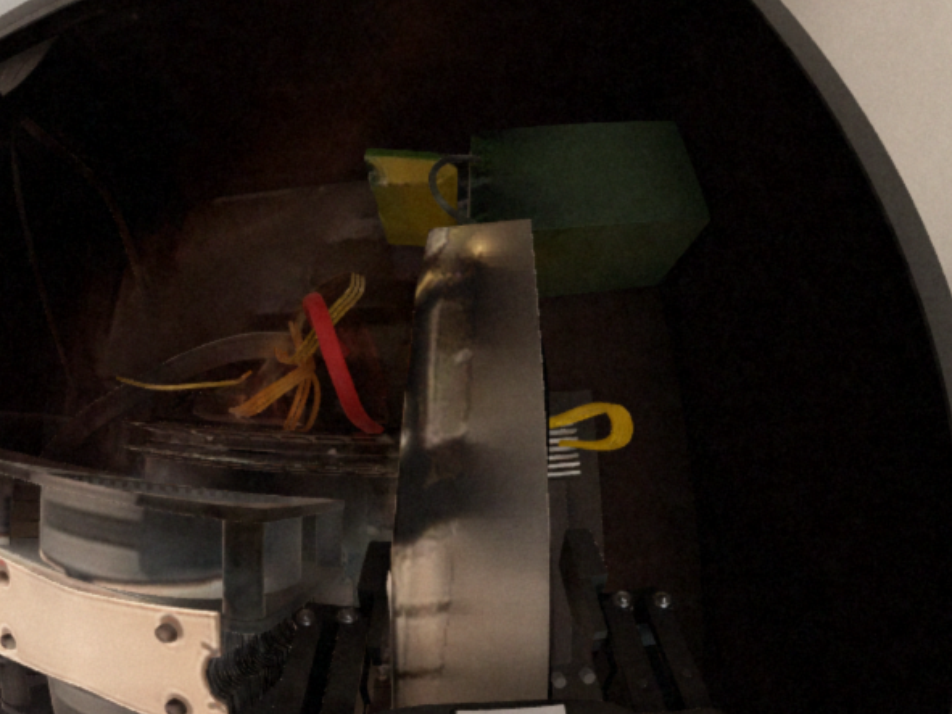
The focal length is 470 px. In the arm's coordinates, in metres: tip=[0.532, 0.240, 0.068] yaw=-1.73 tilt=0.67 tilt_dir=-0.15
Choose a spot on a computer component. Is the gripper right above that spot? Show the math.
Computer component: pixel (480, 347)
Going straight down, the gripper lands at: (470, 537)
Gap right in the image ≈ 0.000 m
Gap up in the image ≈ 0.058 m
Image right, in the arm's axes = (cos(yaw), sin(yaw)) = (cos(-1.73), sin(-1.73)) = (-0.159, -0.987)
Image up, in the arm's axes = (-sin(yaw), cos(yaw)) = (0.987, -0.159)
Move = gap right × image right + gap up × image up = 0.000 × (-0.159, -0.987) + 0.058 × (0.987, -0.159) = (0.057, -0.009) m
New position = tip + move = (0.532, 0.240) + (0.057, -0.009) = (0.589, 0.231) m
Length of the move = √(0.057² + (-0.009)²) = 0.058 m
Lined up (within 0.02 m)? 0.058 ≥ 0.02, so no
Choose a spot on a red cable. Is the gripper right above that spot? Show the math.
Red cable: pixel (351, 410)
Going straight down, the gripper lands at: (470, 537)
Gap right in the image ≈ -0.047 m
Gap up in the image ≈ 0.051 m
Image right, in the arm's axes = (cos(yaw), sin(yaw)) = (cos(-1.73), sin(-1.73)) = (-0.159, -0.987)
Image up, in the arm's axes = (-sin(yaw), cos(yaw)) = (0.987, -0.159)
Move = gap right × image right + gap up × image up = -0.047 × (-0.159, -0.987) + 0.051 × (0.987, -0.159) = (0.058, 0.038) m
New position = tip + move = (0.532, 0.240) + (0.058, 0.038) = (0.590, 0.278) m
Length of the move = √(0.058² + 0.038²) = 0.069 m
Lined up (within 0.02 m)? 0.069 ≥ 0.02, so no
